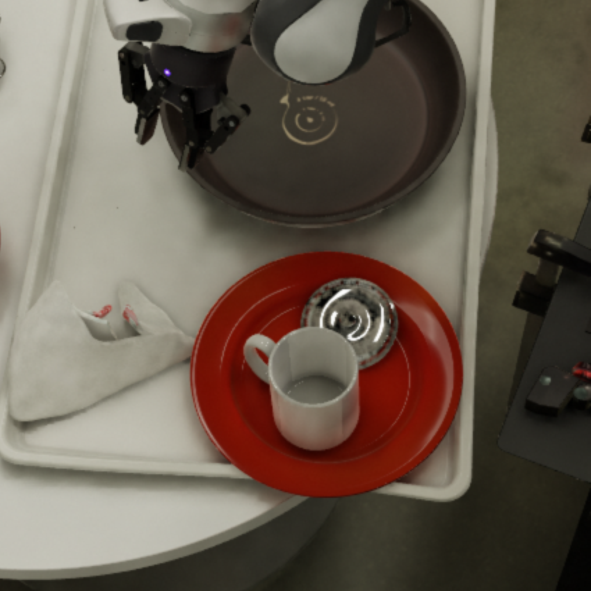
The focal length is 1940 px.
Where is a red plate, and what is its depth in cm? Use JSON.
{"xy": [424, 374], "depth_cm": 183.7}
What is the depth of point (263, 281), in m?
1.901
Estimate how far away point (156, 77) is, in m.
1.770
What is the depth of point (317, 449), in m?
1.814
